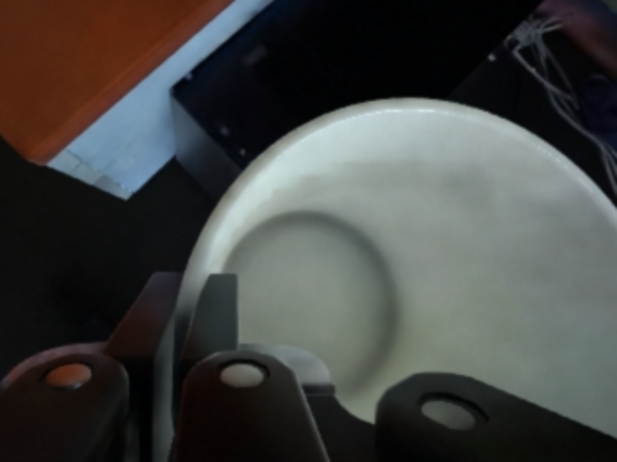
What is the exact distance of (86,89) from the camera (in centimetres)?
27.0

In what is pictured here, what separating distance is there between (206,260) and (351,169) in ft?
0.191

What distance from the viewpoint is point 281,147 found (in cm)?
7.4

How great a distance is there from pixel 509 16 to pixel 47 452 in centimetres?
61.6

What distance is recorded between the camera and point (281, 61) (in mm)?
434

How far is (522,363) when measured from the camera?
121 millimetres

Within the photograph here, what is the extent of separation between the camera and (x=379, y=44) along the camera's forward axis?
0.468m

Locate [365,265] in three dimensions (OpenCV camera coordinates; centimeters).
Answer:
(1.9, 1.1, 16.7)

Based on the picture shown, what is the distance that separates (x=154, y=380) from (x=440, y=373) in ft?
0.107

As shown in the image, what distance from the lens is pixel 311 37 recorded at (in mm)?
443

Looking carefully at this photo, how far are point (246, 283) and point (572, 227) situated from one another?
0.096 m

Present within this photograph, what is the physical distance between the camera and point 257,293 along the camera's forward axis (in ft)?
0.504

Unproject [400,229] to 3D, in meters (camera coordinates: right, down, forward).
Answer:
(0.028, -0.002, 0.147)

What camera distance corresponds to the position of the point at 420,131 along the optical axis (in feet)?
0.303

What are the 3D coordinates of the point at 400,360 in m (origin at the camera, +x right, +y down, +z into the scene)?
(0.029, 0.042, 0.159)

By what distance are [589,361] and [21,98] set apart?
1.074 feet

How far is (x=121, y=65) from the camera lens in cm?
27.7

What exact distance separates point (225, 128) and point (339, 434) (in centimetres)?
40.3
